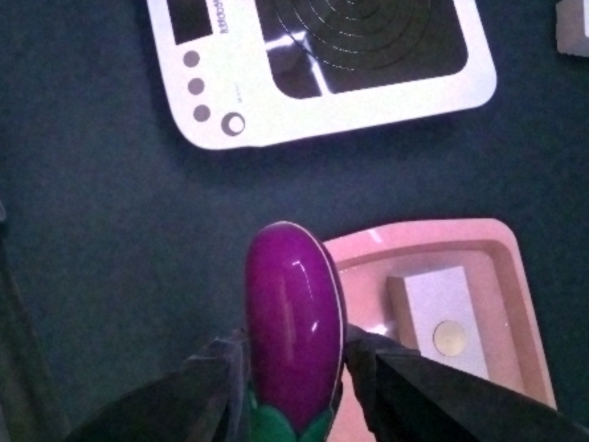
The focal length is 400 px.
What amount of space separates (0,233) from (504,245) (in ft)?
0.93

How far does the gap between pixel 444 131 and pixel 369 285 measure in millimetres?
110

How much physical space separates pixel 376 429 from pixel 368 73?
171 mm

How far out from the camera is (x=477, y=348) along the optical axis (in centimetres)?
22.3

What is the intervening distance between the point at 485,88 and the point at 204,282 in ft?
0.63

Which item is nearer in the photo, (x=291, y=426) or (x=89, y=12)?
(x=291, y=426)

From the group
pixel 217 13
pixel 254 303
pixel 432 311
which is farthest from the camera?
pixel 432 311

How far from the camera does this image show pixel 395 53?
0.711 feet

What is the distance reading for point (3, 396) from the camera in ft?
0.64

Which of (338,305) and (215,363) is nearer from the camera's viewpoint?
(215,363)

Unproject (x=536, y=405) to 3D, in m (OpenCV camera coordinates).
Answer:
(0.043, 0.033, 0.076)

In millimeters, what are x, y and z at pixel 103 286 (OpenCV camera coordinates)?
(-103, 35, 208)

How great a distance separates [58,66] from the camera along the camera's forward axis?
8.32 inches

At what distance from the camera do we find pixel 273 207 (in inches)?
9.08

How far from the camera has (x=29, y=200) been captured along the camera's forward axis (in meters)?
0.20

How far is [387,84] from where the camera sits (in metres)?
0.21

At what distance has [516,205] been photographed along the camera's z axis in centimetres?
26.4

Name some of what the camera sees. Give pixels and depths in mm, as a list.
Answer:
- white toy stove (249,50): 200 mm
- purple eggplant (335,405): 128 mm
